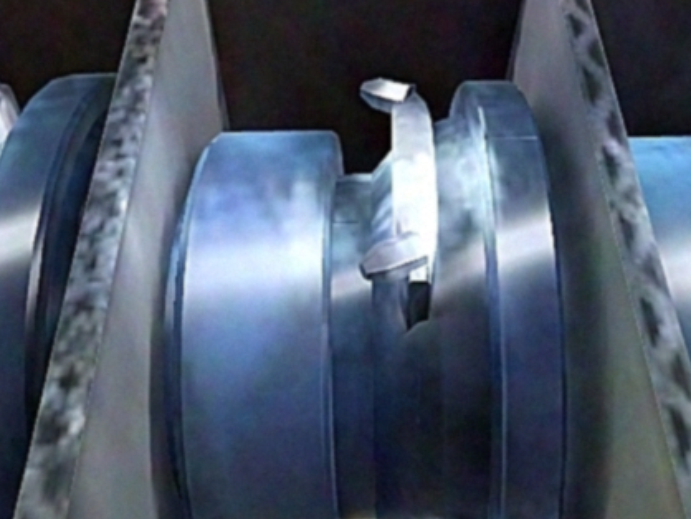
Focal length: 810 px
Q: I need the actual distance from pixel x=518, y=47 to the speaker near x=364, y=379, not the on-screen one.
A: Approximately 5.0 centimetres.
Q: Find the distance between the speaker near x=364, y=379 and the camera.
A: Approximately 7.5 centimetres.
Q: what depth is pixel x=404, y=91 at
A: Approximately 8.1 centimetres.
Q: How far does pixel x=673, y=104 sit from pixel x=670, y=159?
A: Approximately 3.6 centimetres.
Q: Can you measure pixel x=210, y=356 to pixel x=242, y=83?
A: Approximately 5.1 centimetres.
